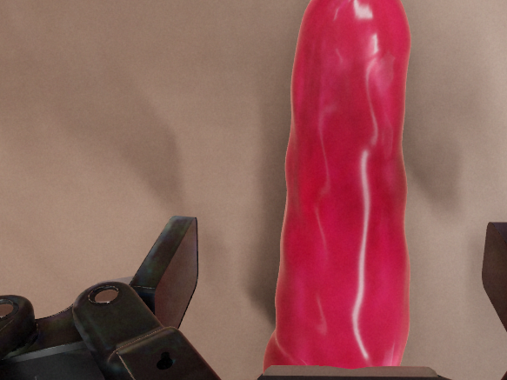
Operator: What is the remaining forward travel for the fingers to reach point [239, 333]? Tell me briefly.
Robot: About 0.012 meters.
Operator: Is the gap between the fingertips and point [469, 196] smaller than 0.059 meters? Reply YES or NO.
Robot: YES.
Operator: How far to the left or right of where the gripper is pointing is point [239, 333]? Answer in a sentence.
Robot: That's 0.038 meters left.
Operator: In the gripper's own coordinates, how far up or down is point [239, 333] from its approach axis? Answer in a sentence.
Robot: It's 0.049 meters down.
